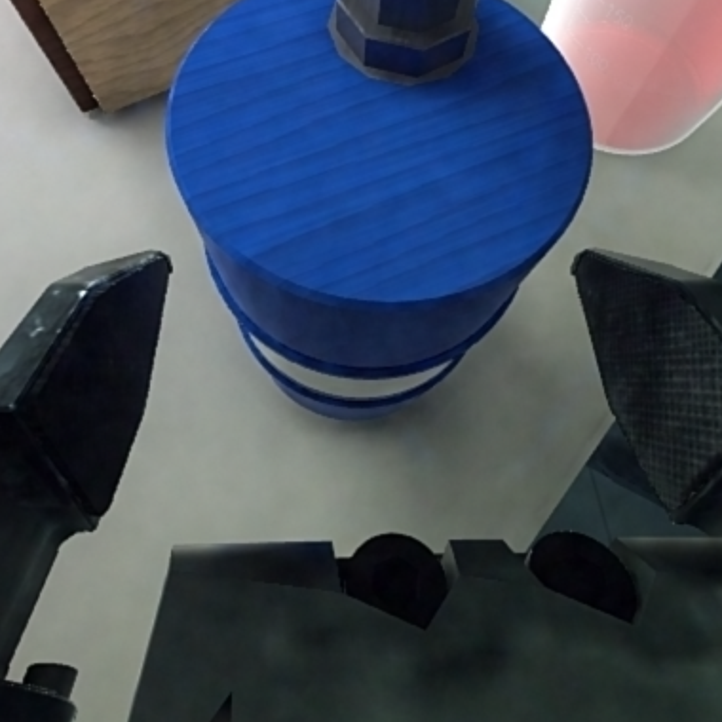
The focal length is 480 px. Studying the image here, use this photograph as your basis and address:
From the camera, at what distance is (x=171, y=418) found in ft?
0.459

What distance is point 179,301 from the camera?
5.89 inches

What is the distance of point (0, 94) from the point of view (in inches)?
6.56

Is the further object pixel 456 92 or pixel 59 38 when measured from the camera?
pixel 59 38

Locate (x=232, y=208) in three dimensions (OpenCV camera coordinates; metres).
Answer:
(-0.016, -0.020, 0.060)

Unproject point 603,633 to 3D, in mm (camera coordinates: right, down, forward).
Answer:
(11, 13, 23)

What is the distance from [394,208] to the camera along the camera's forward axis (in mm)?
62

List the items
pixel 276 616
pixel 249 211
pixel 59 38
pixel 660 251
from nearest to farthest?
pixel 276 616 → pixel 249 211 → pixel 59 38 → pixel 660 251

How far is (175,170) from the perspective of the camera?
0.062m

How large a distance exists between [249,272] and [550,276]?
0.127 meters

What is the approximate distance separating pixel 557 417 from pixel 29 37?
0.763 ft

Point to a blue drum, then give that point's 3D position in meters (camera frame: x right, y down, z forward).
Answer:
[339,185], at (-0.003, -0.023, 0.062)

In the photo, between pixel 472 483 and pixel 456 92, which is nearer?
pixel 456 92

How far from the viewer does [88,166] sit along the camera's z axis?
0.528ft

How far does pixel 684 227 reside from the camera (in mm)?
168

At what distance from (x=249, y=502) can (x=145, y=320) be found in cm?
6.8

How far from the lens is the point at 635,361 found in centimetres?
8.4

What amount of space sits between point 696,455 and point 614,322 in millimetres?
28
